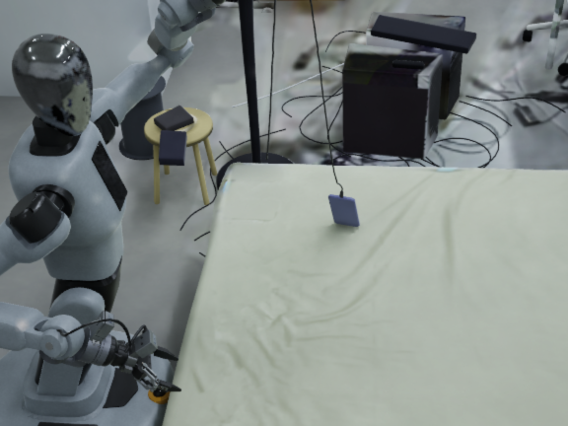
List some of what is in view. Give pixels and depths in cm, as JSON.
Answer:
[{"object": "smartphone", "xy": [345, 212], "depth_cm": 289.1}]

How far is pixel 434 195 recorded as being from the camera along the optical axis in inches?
120.79

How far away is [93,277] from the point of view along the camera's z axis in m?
2.357

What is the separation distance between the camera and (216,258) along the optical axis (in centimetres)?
287.0

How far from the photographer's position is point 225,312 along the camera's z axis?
2684 millimetres

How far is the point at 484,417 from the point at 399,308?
432 mm

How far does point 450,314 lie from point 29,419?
1.232m

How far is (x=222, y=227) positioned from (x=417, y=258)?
62.4cm

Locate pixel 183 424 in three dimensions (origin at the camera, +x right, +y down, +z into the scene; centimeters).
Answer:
(-25.3, 53.5, 236.7)

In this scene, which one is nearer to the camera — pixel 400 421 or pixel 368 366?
pixel 400 421

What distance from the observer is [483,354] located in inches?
98.79

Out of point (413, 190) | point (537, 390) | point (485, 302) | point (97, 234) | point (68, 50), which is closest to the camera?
point (68, 50)

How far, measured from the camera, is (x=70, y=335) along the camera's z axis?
200.6 centimetres

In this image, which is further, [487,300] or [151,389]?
[487,300]

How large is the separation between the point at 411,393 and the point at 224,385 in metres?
0.486

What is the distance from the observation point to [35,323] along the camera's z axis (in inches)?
80.86

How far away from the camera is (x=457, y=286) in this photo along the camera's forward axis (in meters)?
2.722

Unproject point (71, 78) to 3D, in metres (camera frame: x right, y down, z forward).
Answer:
(-0.466, -0.295, 2.044)
